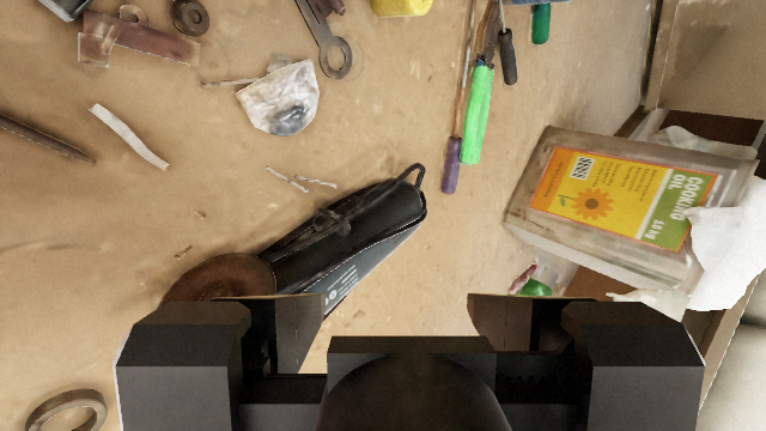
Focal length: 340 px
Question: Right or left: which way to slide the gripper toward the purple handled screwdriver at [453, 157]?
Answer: Going by the photo, right.

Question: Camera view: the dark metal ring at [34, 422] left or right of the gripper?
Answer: Left.

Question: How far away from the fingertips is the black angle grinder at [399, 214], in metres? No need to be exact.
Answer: approx 0.19 m

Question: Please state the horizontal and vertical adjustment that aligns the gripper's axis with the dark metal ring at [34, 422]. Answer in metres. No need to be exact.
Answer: It's 0.27 m to the left and 0.11 m down in the gripper's frame.

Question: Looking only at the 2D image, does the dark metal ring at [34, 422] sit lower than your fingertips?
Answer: Yes.

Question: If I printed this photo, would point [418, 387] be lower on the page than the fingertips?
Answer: Yes.

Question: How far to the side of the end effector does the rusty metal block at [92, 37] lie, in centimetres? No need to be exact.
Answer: About 18 cm to the left, I think.

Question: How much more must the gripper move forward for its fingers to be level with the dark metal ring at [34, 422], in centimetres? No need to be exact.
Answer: 4 cm in the pointing direction.

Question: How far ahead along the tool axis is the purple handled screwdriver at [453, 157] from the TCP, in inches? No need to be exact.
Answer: Estimated 13 in.

